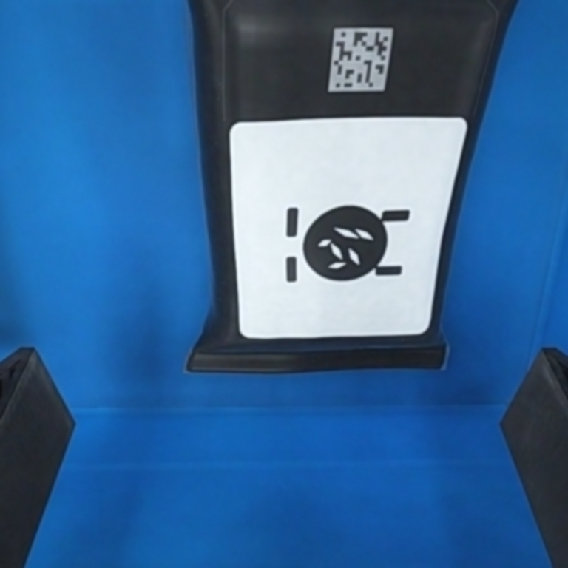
**Depth to the spot at <100, 433>, please. Give it in inches.**
The depth is 7.1 inches.

**What's the difference between how far the spot at <164, 475> is and how far the spot at <565, 424> is from the camera (inches)?**
It's 3.3 inches farther away.

**How far back from the lens is the spot at <421, 268> (inches)?**
It's about 5.3 inches away.

**What is the distance between the spot at <58, 72> and the spot at <16, 98>, measured point to point (inches)?**
Best guess: 0.6 inches.

**How far does the spot at <58, 72> lie from the point of view of this shot (inches)?**
Its depth is about 5.8 inches.

**In this image, is the spot at <16, 98> over 2 inches away from the camera? (Y/N)**
Y

**How far are the spot at <240, 336> and the spot at <565, 424> from each other (inches)?**
Approximately 3.5 inches.

**Estimate the distance from the camera to the spot at <240, 336>. Give it in inches.**
5.8 inches, roughly.

